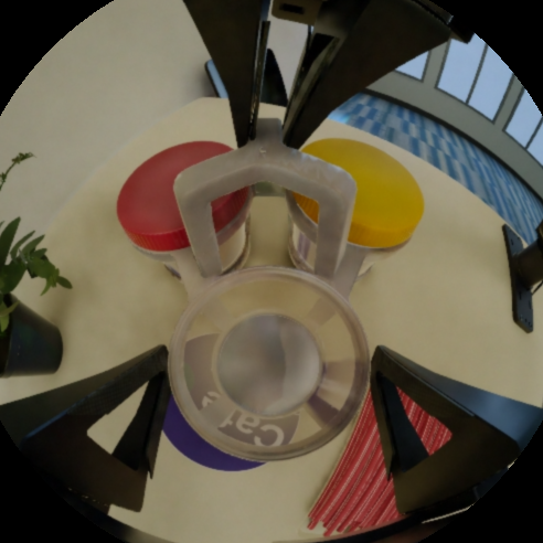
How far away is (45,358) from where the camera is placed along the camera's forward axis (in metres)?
0.115

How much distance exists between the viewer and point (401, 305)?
17.4 centimetres

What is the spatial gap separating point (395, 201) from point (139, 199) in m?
0.155

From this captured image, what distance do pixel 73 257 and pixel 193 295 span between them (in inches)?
9.45

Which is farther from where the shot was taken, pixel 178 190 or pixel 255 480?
pixel 255 480

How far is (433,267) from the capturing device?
19.1cm

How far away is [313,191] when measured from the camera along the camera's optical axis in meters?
0.065

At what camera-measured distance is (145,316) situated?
0.554 feet

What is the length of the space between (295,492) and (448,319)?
21.8 centimetres

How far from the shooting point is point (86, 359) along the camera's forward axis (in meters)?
0.146

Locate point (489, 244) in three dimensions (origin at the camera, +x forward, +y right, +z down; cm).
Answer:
(20.9, 34.1, -4.0)

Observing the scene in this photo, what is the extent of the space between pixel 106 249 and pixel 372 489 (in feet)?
1.139

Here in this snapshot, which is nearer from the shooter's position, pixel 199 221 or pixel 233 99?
pixel 233 99

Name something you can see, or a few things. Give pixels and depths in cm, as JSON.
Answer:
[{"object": "red striped straw", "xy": [340, 468], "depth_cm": 11.0}, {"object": "grey holder", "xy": [290, 170], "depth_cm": 6.4}, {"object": "clear cup", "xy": [286, 366], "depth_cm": 14.3}, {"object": "green fern", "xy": [49, 342], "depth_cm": 12.5}]

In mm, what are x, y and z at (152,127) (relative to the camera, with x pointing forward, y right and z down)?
(321, -243, -293)

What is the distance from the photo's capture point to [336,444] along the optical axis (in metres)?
0.126

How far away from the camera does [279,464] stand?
0.120 m

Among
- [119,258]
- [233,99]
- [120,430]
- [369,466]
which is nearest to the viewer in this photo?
[233,99]
